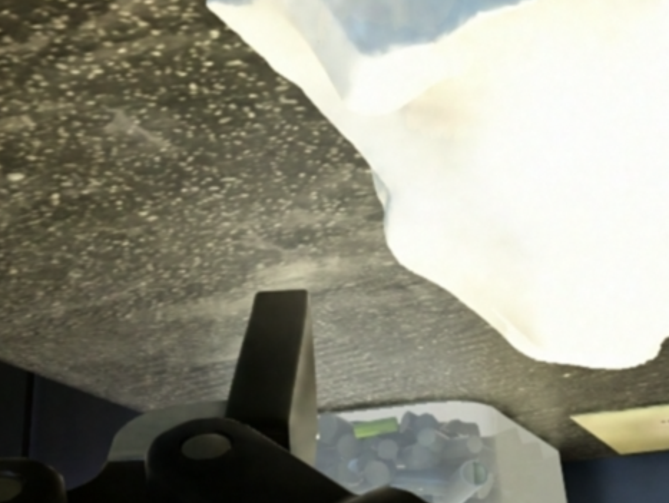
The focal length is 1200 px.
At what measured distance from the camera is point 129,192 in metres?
0.35

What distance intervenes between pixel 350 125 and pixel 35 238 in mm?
176

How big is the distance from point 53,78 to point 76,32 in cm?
2.3

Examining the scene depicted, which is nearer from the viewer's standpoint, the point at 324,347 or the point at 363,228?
the point at 363,228

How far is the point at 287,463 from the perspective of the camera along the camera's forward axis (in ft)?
0.36

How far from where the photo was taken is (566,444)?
728 mm

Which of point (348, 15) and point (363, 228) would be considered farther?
point (363, 228)

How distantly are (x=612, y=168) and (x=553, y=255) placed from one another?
1.9cm

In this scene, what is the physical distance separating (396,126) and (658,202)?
0.170 feet

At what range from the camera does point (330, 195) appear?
13.94 inches

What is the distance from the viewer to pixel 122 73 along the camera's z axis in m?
0.28

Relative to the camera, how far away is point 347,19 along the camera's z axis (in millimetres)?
191

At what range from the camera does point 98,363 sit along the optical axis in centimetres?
52.5

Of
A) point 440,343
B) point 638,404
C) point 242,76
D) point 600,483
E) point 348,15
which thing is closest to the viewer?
point 348,15

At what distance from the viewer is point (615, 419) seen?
2.131 ft

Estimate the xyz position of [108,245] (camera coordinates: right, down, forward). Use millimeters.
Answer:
(-73, -2, 390)

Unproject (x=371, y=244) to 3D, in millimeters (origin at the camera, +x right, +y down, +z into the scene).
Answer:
(12, -2, 393)
